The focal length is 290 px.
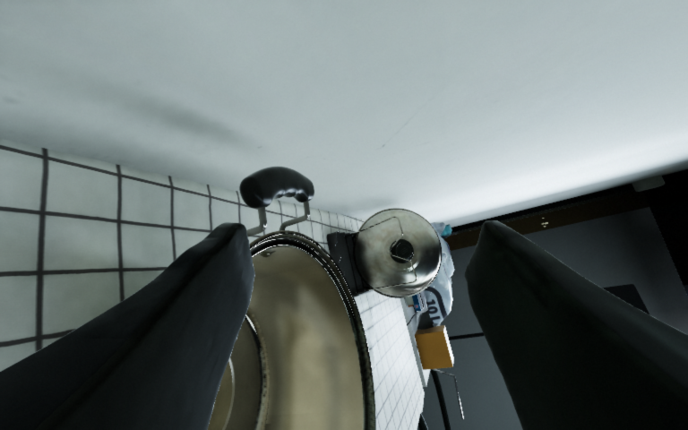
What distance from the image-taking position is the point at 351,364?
0.302 metres

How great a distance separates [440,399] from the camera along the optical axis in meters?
1.557

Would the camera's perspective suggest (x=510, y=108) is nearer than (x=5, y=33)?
No

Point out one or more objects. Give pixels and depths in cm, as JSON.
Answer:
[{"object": "black rack", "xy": [345, 255], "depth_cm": 66.4}, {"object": "brown cardboard box", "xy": [434, 348], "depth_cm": 106.0}]

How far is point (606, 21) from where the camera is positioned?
0.677 ft

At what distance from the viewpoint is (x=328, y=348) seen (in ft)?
1.032

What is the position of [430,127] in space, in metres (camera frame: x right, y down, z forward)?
(0.094, -0.095, 0.321)

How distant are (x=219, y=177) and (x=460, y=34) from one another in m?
0.263

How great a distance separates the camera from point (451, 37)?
18.7 cm

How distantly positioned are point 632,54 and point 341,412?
423 millimetres

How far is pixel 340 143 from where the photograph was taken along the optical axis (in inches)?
12.16

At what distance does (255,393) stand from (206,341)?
1.022ft

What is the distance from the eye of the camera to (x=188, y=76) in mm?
169

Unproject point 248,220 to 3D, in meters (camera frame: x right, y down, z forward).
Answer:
(-0.125, 0.008, 0.387)

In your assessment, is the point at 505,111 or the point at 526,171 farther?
the point at 526,171

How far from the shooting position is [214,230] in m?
0.076

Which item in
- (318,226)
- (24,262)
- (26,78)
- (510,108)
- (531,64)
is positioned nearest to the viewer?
(26,78)

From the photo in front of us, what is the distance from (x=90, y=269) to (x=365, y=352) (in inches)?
9.76
